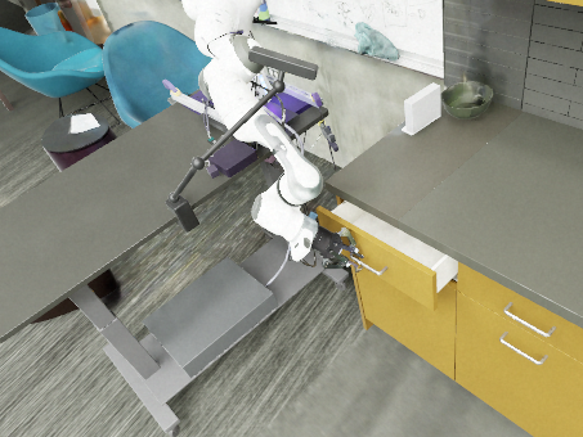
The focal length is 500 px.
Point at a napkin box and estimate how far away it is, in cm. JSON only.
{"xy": [418, 112], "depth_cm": 160.4}
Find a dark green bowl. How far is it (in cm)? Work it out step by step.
Pixel: (463, 94)
Edges: (442, 100), (491, 100)
Span in pixels = 491 − 442 = 49 px
Physical span ≈ 16.5 cm
Depth = focal length × physical span / span in pixels = 500 × 16.5 / 49 = 168.4 cm
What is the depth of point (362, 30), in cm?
206.8
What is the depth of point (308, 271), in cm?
231.2
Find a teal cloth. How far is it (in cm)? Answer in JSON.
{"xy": [376, 41], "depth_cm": 204.4}
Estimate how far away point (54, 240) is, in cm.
152.9
